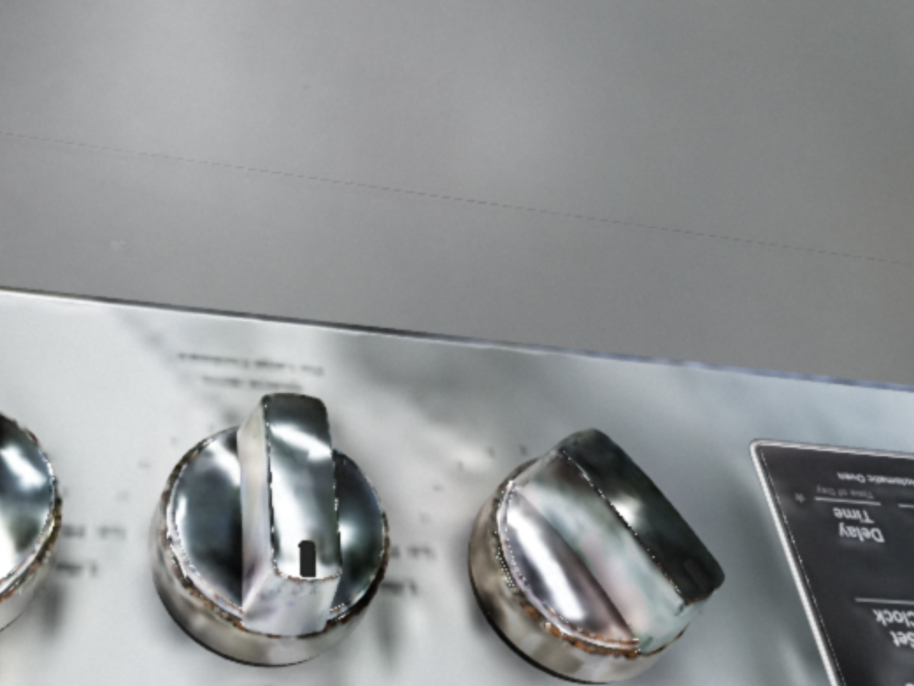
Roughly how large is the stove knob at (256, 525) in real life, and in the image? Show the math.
Real size ~ 5.0 cm
Opposite edges: (204, 438), (330, 648)
Apparent size = sqrt((330 - 204)**2 + (648 - 438)**2) = 245 px
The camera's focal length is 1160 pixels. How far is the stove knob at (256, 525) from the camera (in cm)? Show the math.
Distance from the camera = focal length * real size / apparent size = 1160 * 5.0 / 245 = 23.7 cm
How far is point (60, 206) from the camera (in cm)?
126.1
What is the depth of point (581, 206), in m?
1.44
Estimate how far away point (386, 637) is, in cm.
24.7
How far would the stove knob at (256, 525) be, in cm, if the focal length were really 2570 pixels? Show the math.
Distance from the camera = focal length * real size / apparent size = 2570 * 5.0 / 245 = 52.4 cm
